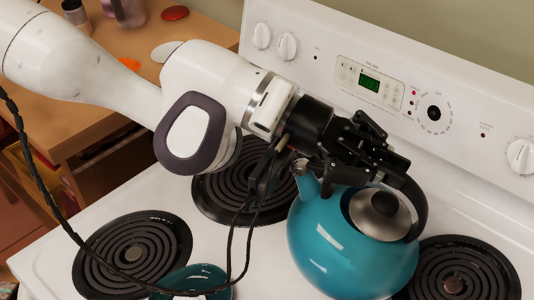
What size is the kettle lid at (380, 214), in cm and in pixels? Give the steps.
True span ≈ 9.4 cm
Opposite edges: (350, 199), (409, 229)
Span in the image = sqrt((409 - 350)^2 + (229 - 199)^2) = 66 px
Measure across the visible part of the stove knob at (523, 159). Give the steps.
True span ≈ 5.0 cm
Opposite edges: (523, 139), (523, 173)
Span in the image = 173 - 139 = 34 px
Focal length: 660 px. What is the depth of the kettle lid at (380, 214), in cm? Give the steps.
Depth = focal length * true span / span in the image = 660 * 9.4 / 66 = 94.0 cm
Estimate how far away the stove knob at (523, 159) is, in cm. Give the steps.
Depth = focal length * true span / span in the image = 660 * 5.0 / 34 = 97.1 cm
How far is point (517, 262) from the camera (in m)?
1.014
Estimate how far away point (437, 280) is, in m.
0.984
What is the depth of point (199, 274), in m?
1.031
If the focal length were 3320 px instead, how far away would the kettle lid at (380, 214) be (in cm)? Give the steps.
Depth = focal length * true span / span in the image = 3320 * 9.4 / 66 = 472.8 cm
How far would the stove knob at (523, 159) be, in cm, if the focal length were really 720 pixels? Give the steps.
Depth = focal length * true span / span in the image = 720 * 5.0 / 34 = 105.9 cm
